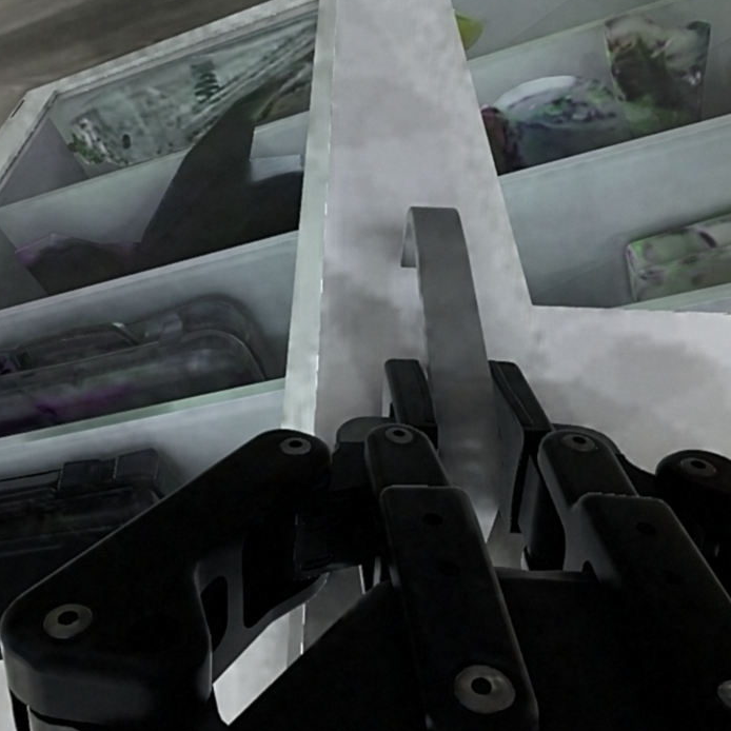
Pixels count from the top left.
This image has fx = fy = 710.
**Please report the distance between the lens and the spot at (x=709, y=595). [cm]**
9 centimeters

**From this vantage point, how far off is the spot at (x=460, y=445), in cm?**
15 centimeters

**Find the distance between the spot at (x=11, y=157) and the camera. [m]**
0.97 meters

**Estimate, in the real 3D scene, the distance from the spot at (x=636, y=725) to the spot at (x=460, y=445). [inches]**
3 inches

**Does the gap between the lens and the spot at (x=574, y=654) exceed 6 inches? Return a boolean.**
false

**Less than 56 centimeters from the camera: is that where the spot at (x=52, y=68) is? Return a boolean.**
false

